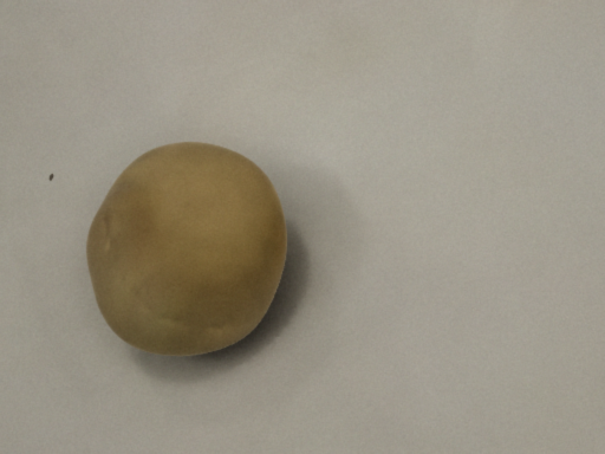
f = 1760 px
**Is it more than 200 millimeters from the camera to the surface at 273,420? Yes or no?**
yes

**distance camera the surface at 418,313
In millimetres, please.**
The depth is 533 millimeters.

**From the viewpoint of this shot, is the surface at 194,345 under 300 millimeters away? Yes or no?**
no

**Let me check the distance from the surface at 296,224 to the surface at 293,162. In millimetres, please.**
~25 millimeters

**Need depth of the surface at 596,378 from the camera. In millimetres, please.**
The camera is 505 millimeters from the surface at 596,378.

